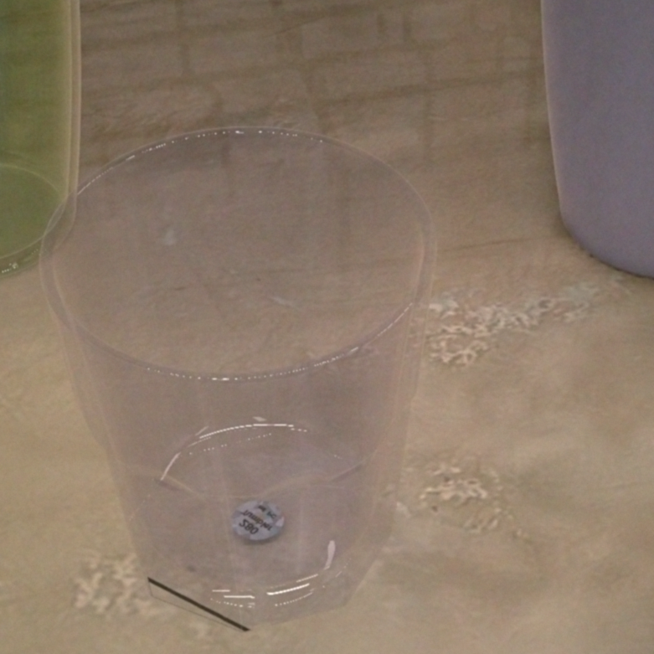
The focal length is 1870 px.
- Please tell me the depth of the clear cup seen at 258,275 as seen from the camera. I need it in centimetres. Spell it out.
- Forty-four centimetres.
- how much further back is the spot at 480,226 compared to the spot at 589,28
I need it in centimetres. Spell it out.
- Seven centimetres.
- Estimate how far from the lens the spot at 309,27 is. I need it in centimetres. Spell it out.
- Sixty-one centimetres.
- Let me know whether the spot at 582,213 is farther from the camera than 30 centimetres. Return a boolean.
- True
- Compute the norm of the vector from the clear cup seen at 258,275 to the spot at 309,27. I need it in centimetres. Spell it out.
- Twenty centimetres.
- Is the spot at 442,646 in excess of 20 centimetres from the lens? Return a boolean.
- True
- Of the spot at 456,173 and the spot at 130,549, which lies nearer to the camera?
- The spot at 130,549.
